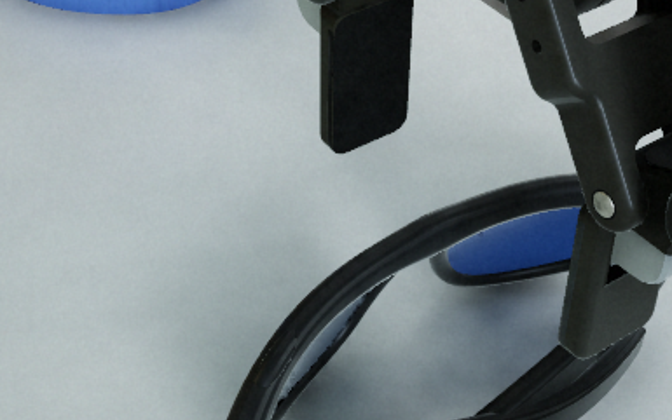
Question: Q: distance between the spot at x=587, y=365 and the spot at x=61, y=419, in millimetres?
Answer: 118 mm.

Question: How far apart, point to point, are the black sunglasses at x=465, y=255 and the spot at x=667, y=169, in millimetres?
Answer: 107 mm.

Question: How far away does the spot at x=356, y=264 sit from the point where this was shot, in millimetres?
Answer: 282 mm.

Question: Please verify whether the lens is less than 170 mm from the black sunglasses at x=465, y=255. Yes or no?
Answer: No.

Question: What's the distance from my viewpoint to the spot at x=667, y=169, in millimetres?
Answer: 219 mm.

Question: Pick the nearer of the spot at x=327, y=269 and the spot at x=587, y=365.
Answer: The spot at x=587, y=365.

